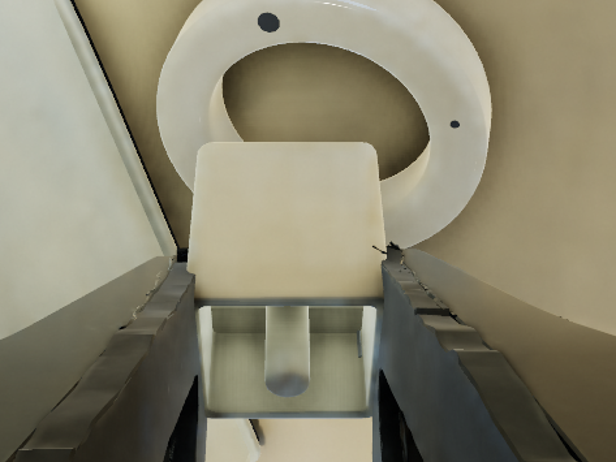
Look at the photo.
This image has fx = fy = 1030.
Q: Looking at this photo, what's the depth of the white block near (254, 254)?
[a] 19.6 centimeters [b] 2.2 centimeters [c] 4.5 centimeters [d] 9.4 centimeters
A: [d] 9.4 centimeters
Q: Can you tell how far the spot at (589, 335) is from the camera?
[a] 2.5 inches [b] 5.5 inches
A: [a] 2.5 inches
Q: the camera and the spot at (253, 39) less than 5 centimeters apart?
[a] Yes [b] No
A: [b] No
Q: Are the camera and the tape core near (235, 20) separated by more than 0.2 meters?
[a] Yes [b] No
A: [b] No
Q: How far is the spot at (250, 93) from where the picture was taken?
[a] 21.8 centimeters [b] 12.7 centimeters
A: [b] 12.7 centimeters
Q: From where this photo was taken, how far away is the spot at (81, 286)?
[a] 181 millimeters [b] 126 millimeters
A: [b] 126 millimeters
